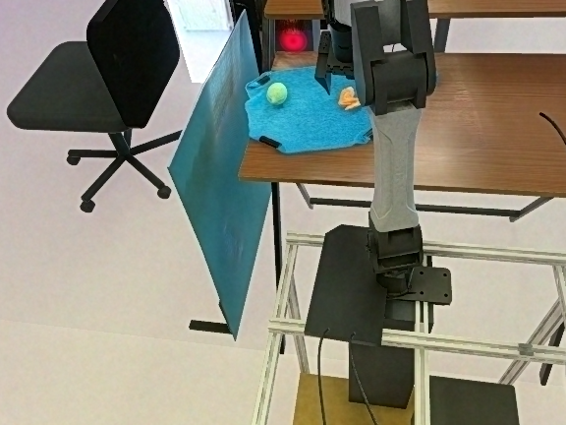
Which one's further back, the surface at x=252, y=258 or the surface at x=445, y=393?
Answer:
The surface at x=252, y=258.
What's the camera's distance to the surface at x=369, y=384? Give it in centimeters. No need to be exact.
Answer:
Approximately 106 cm.
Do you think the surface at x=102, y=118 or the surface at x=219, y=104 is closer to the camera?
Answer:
The surface at x=219, y=104.
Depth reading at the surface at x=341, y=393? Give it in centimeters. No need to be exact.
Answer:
Approximately 119 cm.
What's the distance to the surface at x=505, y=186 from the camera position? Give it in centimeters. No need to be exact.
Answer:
Approximately 86 cm.
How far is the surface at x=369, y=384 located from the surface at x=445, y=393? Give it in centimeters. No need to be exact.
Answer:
Approximately 21 cm.
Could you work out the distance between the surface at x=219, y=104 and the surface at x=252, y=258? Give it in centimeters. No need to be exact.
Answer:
Approximately 64 cm.
